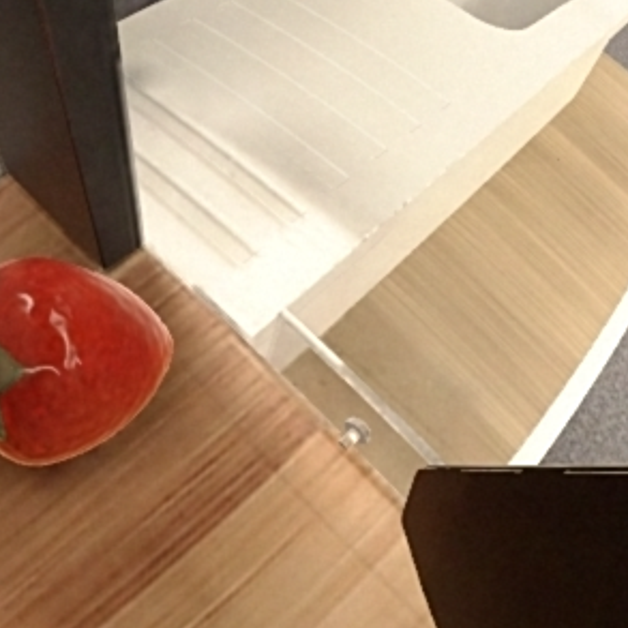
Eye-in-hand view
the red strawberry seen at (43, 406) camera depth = 0.092 meters.
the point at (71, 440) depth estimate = 0.099 meters.
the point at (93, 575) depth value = 0.111 meters.
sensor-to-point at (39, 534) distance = 0.113 meters.
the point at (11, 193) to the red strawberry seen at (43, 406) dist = 0.086 meters.
